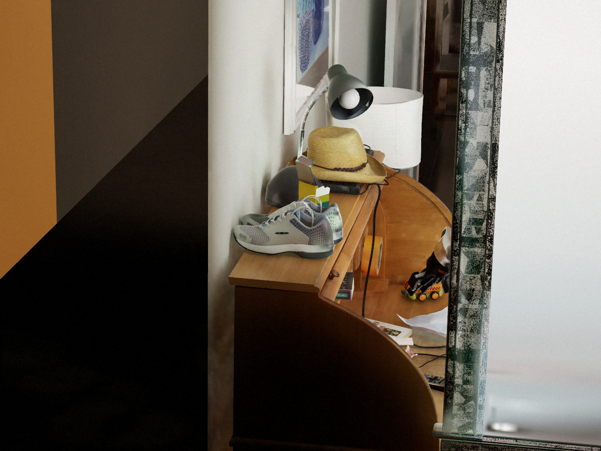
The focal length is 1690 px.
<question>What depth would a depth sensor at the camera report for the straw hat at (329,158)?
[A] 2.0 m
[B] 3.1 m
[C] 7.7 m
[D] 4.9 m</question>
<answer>D</answer>
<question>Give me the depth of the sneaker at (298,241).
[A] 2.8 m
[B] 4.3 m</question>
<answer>B</answer>
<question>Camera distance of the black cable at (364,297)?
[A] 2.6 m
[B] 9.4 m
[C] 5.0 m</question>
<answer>C</answer>
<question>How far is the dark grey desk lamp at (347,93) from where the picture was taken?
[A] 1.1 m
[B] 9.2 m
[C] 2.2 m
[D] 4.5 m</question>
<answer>D</answer>
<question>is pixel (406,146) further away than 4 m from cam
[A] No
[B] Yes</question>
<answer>B</answer>
